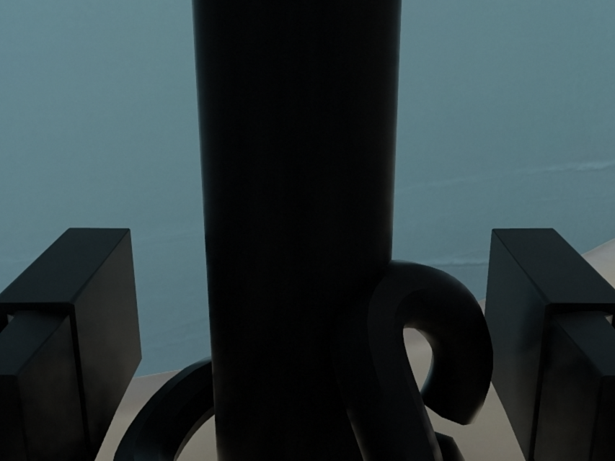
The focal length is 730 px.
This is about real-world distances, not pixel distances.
Distance of the point at <116, 240> relative to the point at <370, 185>? Reply in plain English.
Straight-line distance, the point at <370, 185> to the point at <116, 240>: 3.4 centimetres.
From where this photo was taken, how far away is the point at <363, 266>? Answer in a sentence.
Seen from the camera, the point at <363, 266> lies at a depth of 6.4 centimetres.
Less than 6 centimetres between the lens and the point at <173, 386>?
no
